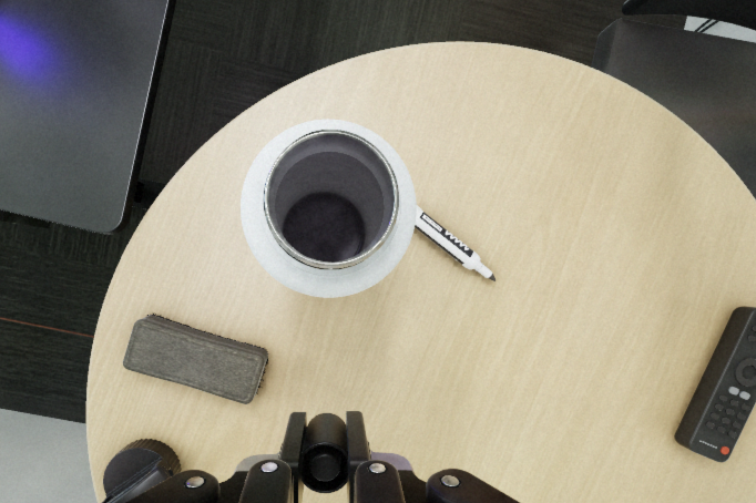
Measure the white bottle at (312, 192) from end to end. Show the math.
Actual span ≈ 8.6 cm
Edges: (266, 146), (391, 271)
Apparent span = √((391 - 266)² + (271 - 146)²) = 177 px
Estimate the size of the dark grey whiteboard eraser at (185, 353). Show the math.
Actual span ≈ 12.7 cm
Edges: (129, 337), (261, 376)
Apparent span = √((261 - 129)² + (376 - 337)²) = 138 px
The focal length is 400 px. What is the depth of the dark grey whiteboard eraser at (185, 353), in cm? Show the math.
Depth = focal length × actual span / apparent span = 400 × 12.7 / 138 = 36.8 cm
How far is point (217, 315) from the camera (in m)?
0.40
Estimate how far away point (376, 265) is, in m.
0.20
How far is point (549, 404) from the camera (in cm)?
42.0
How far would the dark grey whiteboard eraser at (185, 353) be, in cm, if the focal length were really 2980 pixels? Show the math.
Depth = focal length × actual span / apparent span = 2980 × 12.7 / 138 = 274.2 cm
